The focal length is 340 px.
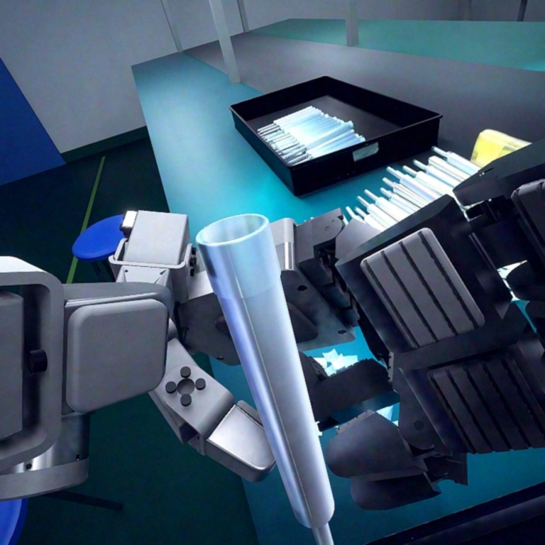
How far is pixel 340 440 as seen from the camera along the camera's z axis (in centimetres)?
11.7

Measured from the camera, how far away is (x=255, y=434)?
12.1 centimetres

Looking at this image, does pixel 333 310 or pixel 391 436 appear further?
pixel 333 310

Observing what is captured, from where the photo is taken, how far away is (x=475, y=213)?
0.066 metres

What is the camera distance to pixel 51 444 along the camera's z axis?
2.37 inches

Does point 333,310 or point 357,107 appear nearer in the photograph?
point 333,310

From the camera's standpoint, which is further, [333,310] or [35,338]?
[333,310]

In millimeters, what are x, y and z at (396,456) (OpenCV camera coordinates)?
(38, 57, 107)

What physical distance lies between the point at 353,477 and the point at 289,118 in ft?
2.663

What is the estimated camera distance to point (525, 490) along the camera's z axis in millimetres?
209

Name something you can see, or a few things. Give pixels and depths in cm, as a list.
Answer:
- long tube [248, 254]: 7.0 cm
- black tray [387, 145]: 64.6 cm
- long whitish cylinder [394, 211]: 48.9 cm

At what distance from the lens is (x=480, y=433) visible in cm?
7.2

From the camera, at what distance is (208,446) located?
0.398 ft

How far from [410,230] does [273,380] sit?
4.9 cm

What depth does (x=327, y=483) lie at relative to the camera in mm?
117

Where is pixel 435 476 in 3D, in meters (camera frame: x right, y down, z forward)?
(0.061, 0.076, 0.129)

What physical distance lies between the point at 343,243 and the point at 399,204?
39.0cm
